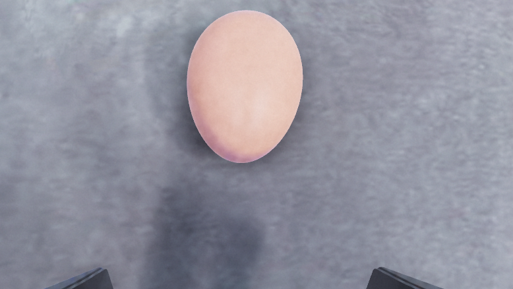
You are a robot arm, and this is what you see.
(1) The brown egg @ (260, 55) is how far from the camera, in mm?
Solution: 135 mm
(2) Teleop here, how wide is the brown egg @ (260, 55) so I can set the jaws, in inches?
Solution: 1.6 in
